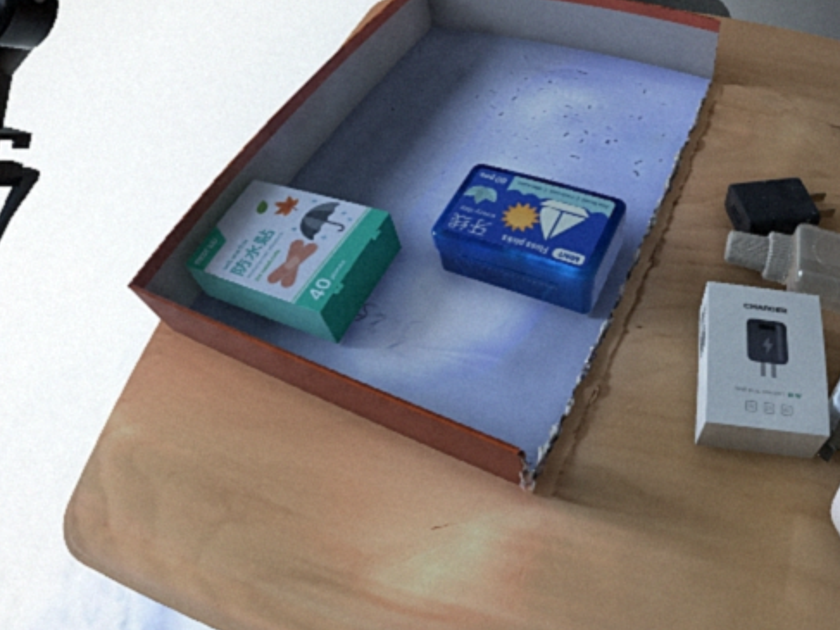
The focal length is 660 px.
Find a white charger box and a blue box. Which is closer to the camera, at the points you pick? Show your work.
White charger box: pixel (777, 351), depth: about 26.4 cm
Blue box: pixel (580, 237), depth: about 29.7 cm
Depths: 26.4 < 29.7
Answer: white charger box
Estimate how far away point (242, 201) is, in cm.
35.2
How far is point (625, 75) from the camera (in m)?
0.401
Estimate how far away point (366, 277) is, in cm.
32.9
